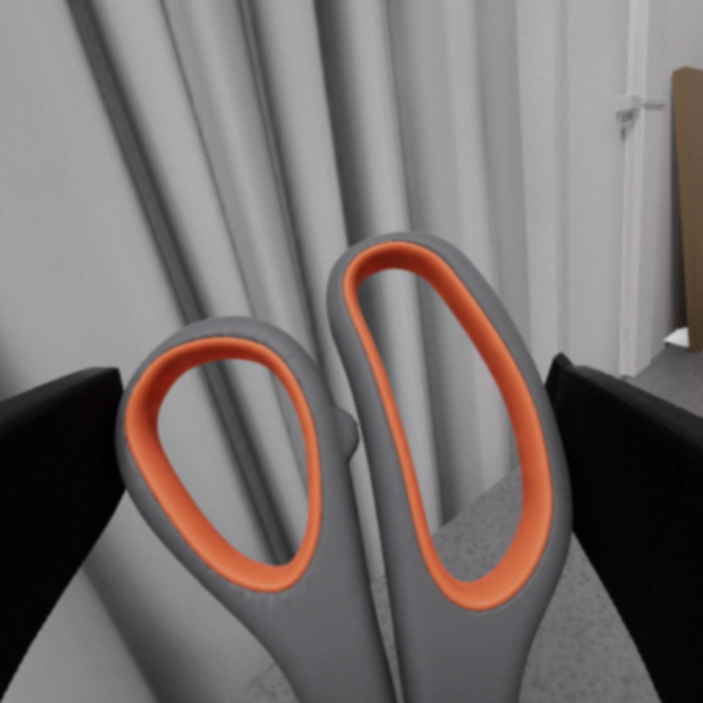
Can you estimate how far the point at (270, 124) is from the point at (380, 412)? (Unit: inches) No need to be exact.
12

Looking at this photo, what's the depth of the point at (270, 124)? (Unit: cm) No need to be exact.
32

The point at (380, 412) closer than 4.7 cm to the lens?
no

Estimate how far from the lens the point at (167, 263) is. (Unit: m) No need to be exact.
0.31

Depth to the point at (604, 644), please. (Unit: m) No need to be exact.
0.31

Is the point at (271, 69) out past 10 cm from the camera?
yes

